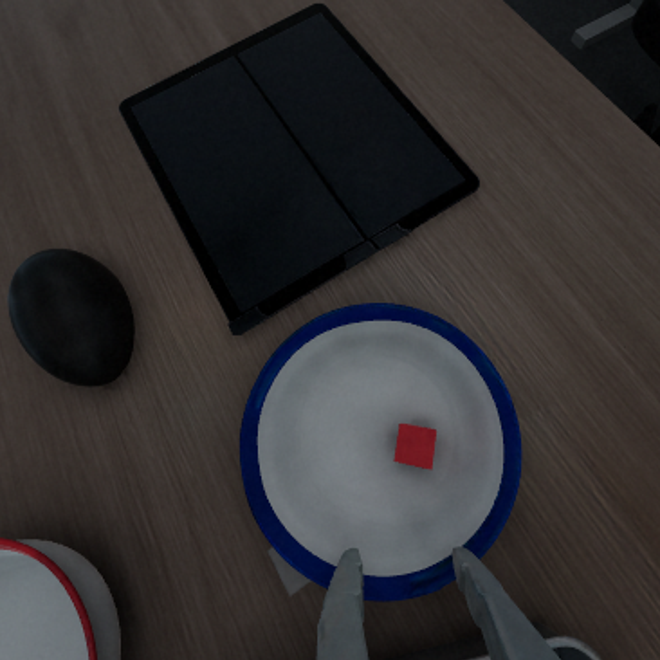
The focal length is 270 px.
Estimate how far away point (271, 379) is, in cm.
15.2
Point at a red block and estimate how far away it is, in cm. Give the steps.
Pixel: (419, 449)
Opposite edges: (412, 465), (418, 425)
Apparent span = √((418 - 412)² + (465 - 425)²) = 40 px
Real span ≈ 2.0 cm
Depth = focal length · real span / apparent span = 270 · 2.0 / 40 = 13.5 cm
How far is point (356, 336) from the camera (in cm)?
16.5
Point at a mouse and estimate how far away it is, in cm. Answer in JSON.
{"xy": [60, 302], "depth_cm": 16.7}
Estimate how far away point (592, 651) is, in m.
0.12
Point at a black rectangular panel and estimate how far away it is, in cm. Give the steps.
Pixel: (294, 202)
Opposite edges: (177, 219), (411, 101)
Apparent span = √((411 - 177)² + (219 - 101)²) = 262 px
Real span ≈ 21.4 cm
Depth = focal length · real span / apparent span = 270 · 21.4 / 262 = 22.1 cm
